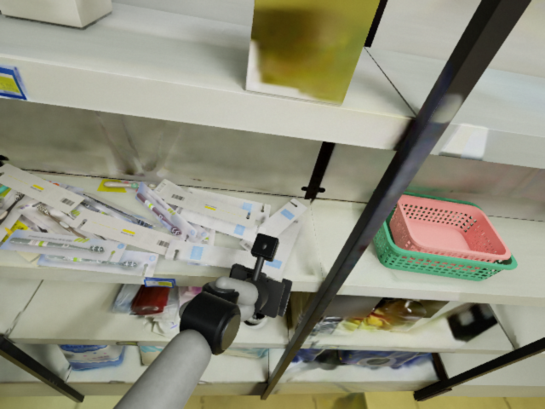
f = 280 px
The green plastic basket seen at (392,258) is at a depth of 71 cm.
The pink basket seen at (446,235) is at a depth of 86 cm.
The toothbrush packet seen at (24,242) is at a depth of 59 cm.
The spot at pixel (114,188) is at a depth of 79 cm.
The spot at pixel (0,102) is at a depth of 65 cm.
The spot at pixel (211,189) is at a depth of 86 cm.
